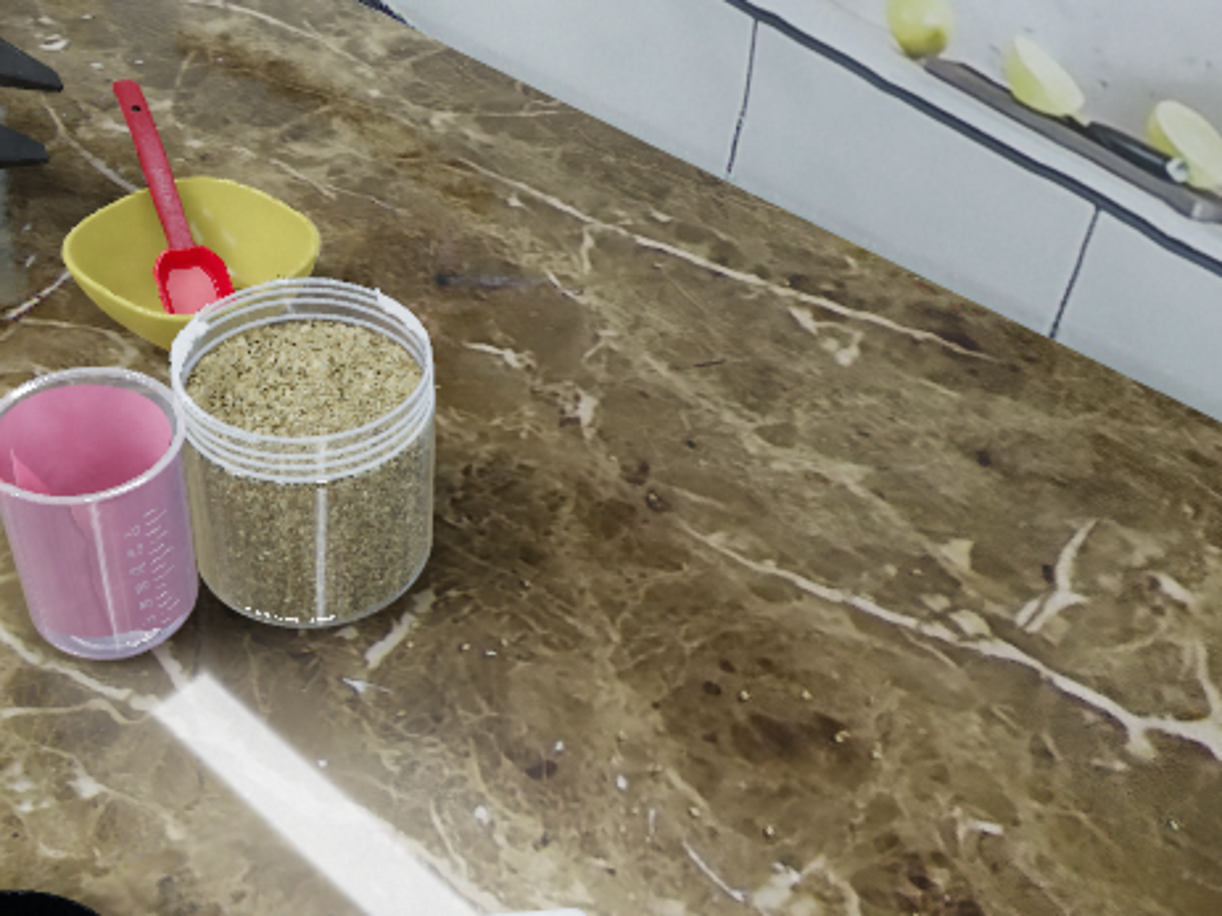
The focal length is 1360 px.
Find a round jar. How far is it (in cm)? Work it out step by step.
Pixel: (302, 360)
Edges: (303, 277), (303, 627)
Size in pixels = 627 − 277 = 350 px
True size ≈ 12.0 cm
Distance from the camera = focal length × true size ÷ size in pixels = 1360 × 12.0 ÷ 350 = 46.6 cm
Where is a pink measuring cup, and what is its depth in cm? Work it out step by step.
Pixel: (96, 571)
Edges: (67, 370), (89, 659)
Size in pixels = √((89 − 67)² + (659 − 370)²) = 290 px
True size ≈ 9.4 cm
Distance from the camera = focal length × true size ÷ size in pixels = 1360 × 9.4 ÷ 290 = 44.1 cm
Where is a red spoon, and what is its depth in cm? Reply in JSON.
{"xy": [201, 283], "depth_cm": 58.4}
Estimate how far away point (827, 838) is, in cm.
42.3
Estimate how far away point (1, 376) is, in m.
0.554
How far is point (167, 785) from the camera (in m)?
0.419
